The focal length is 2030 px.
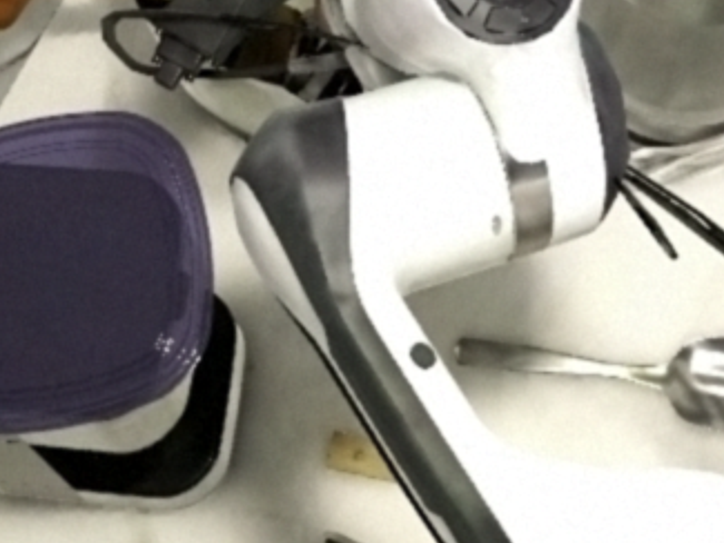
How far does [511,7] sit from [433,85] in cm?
7.1

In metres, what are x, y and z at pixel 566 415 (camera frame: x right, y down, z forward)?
(0.135, 0.095, 1.338)

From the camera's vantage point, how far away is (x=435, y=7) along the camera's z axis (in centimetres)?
87.0

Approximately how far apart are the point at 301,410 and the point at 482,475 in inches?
19.91

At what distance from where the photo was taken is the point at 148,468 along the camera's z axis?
1303 mm

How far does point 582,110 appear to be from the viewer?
0.915 meters

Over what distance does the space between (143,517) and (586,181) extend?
1.721ft

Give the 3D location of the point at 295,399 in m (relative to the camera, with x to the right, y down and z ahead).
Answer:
(-0.044, 0.085, 1.358)

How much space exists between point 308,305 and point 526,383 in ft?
1.521

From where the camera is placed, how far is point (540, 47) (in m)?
0.881

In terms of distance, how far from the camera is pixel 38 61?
145.0 centimetres

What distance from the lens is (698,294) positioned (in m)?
1.355

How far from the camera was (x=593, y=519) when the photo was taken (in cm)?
84.1

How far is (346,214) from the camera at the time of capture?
0.892m
